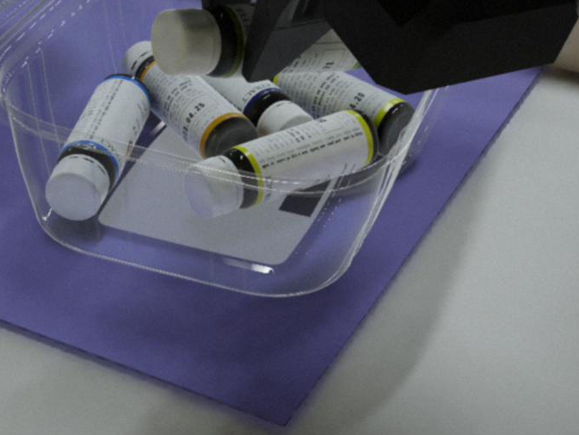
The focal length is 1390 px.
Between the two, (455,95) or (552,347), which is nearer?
(552,347)

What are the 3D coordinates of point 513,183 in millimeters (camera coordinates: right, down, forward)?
(89, -13, 557)

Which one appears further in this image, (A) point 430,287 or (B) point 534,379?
(A) point 430,287

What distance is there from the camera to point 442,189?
1.789 ft

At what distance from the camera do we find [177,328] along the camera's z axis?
0.463 metres

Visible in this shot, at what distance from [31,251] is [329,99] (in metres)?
0.139

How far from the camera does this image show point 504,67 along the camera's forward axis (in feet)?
1.189

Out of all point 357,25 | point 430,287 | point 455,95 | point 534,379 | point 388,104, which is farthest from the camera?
point 455,95

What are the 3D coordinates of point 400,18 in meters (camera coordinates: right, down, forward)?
(0.027, -0.048, 0.335)

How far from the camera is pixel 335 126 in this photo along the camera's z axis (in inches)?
20.93

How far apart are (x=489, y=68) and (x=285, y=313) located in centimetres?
14.5

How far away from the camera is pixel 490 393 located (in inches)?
17.69

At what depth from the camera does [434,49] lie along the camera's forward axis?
339mm

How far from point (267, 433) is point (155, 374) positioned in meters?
0.042

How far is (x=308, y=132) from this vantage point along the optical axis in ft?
1.725

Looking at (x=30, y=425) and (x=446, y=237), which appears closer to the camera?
(x=30, y=425)

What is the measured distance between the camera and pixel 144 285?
0.482 m

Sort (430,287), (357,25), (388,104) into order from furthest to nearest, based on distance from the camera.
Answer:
1. (388,104)
2. (430,287)
3. (357,25)

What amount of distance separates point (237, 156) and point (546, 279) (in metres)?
0.120

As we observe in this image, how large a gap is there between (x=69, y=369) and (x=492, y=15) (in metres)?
0.187

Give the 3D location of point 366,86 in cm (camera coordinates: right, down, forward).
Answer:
(3.1, -5.2, 55.8)

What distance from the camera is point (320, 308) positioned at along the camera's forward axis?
47.7cm

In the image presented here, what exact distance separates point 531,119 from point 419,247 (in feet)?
0.380
